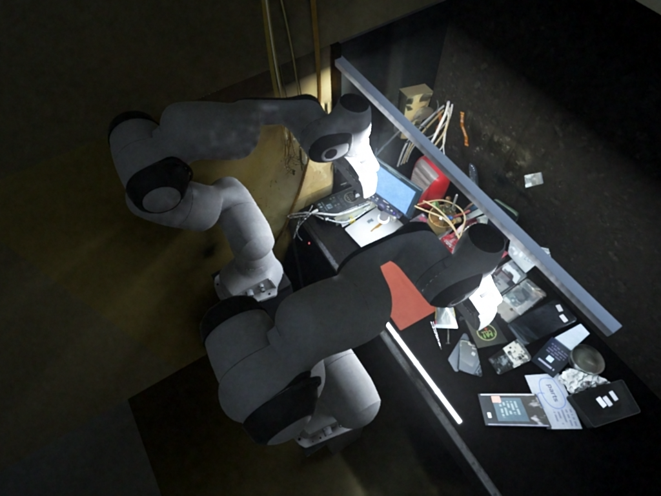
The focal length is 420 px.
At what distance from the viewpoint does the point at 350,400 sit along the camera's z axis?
2.695ft

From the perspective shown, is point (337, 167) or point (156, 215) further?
point (337, 167)

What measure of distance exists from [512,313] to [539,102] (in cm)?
62.2

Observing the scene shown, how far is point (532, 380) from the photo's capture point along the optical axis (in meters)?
1.215

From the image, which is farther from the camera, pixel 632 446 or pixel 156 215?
pixel 632 446

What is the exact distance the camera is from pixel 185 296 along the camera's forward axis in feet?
5.137

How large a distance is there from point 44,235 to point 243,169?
1.712 feet

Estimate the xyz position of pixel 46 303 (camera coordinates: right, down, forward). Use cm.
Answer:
(-80.8, 15.7, 120.0)

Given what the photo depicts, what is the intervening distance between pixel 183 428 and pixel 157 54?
161.6cm

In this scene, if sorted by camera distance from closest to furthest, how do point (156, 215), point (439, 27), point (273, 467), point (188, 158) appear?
point (188, 158), point (156, 215), point (439, 27), point (273, 467)

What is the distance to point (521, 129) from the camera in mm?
1157

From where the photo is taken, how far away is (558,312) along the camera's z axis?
1.297 m

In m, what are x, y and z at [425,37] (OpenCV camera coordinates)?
(0.268, -0.598, 1.198)

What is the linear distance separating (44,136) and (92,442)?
1565mm

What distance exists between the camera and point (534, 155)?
116.0cm

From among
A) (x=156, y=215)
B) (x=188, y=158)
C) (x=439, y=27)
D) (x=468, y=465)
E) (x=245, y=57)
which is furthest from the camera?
(x=468, y=465)

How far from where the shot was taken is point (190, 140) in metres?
0.761

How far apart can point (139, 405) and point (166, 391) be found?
0.132 m

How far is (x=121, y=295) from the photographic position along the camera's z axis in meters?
1.357

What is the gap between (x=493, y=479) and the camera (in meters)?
1.098

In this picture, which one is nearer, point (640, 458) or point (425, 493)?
point (640, 458)

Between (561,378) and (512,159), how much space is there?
641 mm

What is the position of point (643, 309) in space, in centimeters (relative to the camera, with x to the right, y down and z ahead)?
(80.7, 15.9, 108.8)
